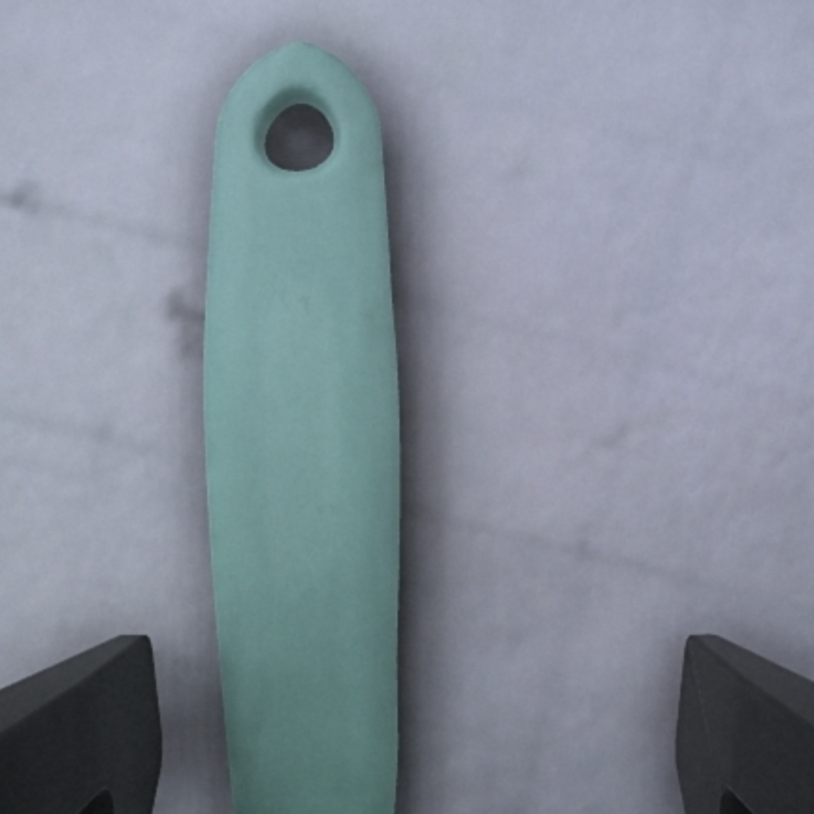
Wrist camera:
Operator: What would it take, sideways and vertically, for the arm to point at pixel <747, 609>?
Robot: 3.2 centimeters right / 0.5 centimeters up
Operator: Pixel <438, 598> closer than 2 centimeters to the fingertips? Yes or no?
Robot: yes
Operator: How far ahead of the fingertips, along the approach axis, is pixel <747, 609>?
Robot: 0.6 centimeters
